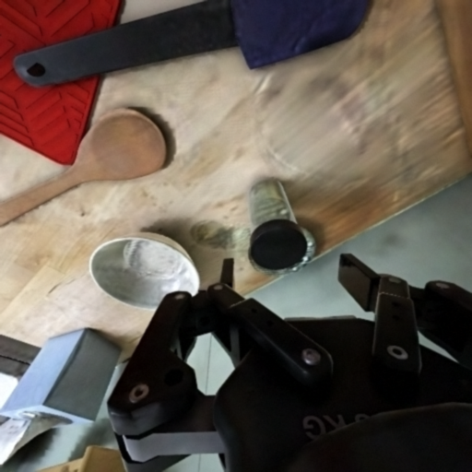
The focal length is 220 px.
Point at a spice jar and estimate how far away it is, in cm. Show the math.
Position in the image: (273, 205)
Edges: (248, 208), (287, 198)
Span in the image = √((287 - 248)² + (208 - 198)²) = 40 px
True span ≈ 4.3 cm
Depth = focal length · true span / span in the image = 220 · 4.3 / 40 = 23.6 cm
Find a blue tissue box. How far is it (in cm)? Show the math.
Position in the image: (79, 395)
Edges: (31, 363), (100, 406)
Span in the image = √((100 - 31)² + (406 - 363)²) = 81 px
True span ≈ 16.4 cm
Depth = focal length · true span / span in the image = 220 · 16.4 / 81 = 44.5 cm
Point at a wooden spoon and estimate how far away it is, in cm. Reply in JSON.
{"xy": [117, 134], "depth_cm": 23.4}
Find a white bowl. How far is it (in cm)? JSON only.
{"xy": [135, 265], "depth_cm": 34.6}
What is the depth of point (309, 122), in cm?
23.4
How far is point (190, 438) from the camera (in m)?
0.061
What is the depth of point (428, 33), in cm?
19.3
